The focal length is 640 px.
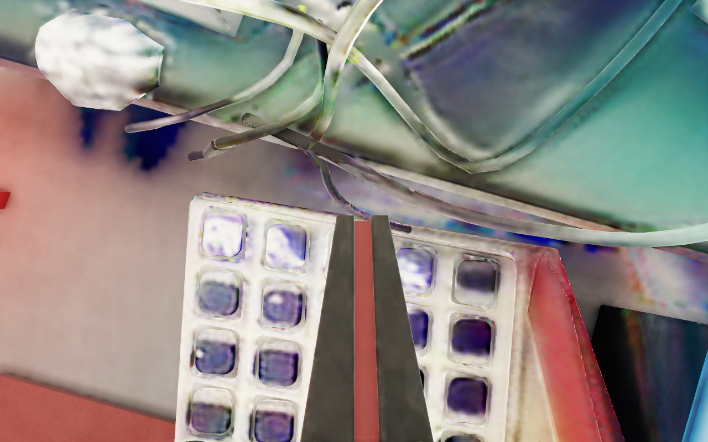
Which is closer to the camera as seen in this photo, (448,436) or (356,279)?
(356,279)

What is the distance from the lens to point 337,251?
0.157 meters

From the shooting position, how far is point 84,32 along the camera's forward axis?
0.313 m

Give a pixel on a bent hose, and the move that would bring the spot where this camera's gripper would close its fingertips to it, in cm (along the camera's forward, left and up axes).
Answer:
[336,67], offset (11.2, 1.0, 7.8)

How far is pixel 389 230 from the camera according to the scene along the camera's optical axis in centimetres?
16.4

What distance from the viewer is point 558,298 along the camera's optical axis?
0.660 meters

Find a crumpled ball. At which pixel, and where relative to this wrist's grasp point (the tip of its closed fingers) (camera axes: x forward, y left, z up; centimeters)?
(115, 50), offset (13.8, 11.8, 9.2)

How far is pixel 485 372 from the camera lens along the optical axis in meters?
0.656

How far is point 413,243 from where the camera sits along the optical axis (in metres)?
0.654

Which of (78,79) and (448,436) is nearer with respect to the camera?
(78,79)

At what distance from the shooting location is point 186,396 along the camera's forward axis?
656mm

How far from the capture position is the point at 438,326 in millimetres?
655

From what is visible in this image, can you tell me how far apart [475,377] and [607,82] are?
41.4 cm

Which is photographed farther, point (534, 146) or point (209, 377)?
point (209, 377)

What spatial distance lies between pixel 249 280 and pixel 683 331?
56.9 centimetres

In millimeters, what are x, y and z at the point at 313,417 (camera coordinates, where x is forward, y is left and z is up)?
(116, 7, -35)

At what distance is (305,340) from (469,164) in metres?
0.381

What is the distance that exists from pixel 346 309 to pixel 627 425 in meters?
0.906

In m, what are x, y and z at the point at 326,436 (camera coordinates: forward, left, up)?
(0.112, 0.005, -0.038)
